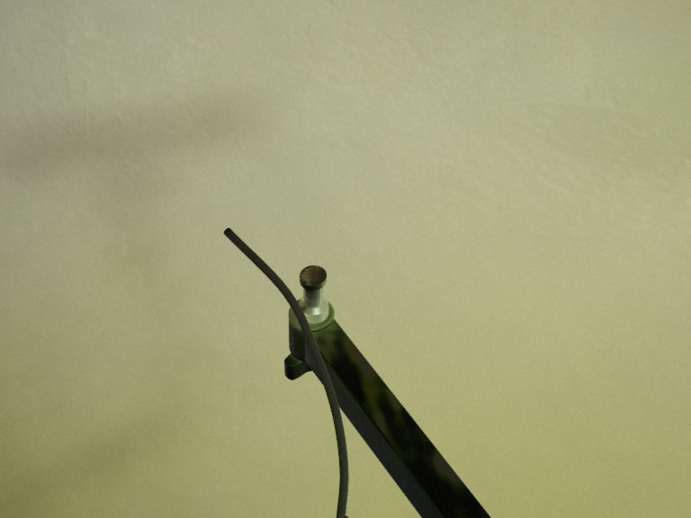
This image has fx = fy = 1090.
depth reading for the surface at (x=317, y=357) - 454 millimeters
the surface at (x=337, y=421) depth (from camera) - 442 millimeters
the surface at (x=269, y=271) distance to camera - 471 millimeters
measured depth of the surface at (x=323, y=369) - 451 millimeters
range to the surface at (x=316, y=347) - 456 millimeters
